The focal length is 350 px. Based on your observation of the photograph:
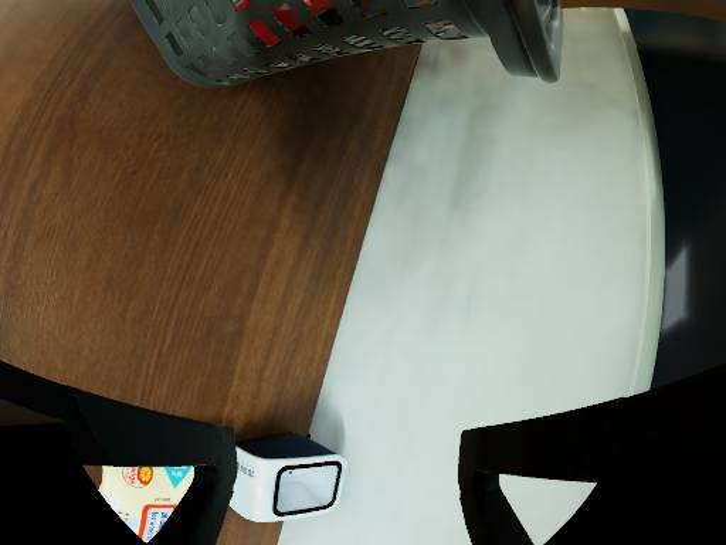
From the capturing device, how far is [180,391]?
0.929 ft

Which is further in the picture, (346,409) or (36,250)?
(346,409)

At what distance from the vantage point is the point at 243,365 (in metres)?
0.34

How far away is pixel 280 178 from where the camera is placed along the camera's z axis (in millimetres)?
352

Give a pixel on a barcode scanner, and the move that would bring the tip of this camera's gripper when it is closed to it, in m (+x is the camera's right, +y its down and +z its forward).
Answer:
[291, 491], offset (-0.079, 0.208, 0.265)

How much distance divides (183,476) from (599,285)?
1.456 ft

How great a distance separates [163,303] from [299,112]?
0.25 metres

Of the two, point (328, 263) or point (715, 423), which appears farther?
point (328, 263)

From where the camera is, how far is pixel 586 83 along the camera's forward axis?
35.6 centimetres

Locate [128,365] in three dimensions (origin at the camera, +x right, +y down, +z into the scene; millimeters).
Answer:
(-199, 79, 240)

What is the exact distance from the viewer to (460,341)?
0.37 m

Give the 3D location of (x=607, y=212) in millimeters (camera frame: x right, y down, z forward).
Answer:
(266, -66, 309)

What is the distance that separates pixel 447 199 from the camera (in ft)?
1.41

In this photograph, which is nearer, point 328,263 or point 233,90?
point 233,90

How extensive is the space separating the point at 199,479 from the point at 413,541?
1.214ft

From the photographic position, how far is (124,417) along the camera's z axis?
0.128 ft

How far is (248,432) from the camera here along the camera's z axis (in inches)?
13.90

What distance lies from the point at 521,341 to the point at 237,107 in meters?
0.37
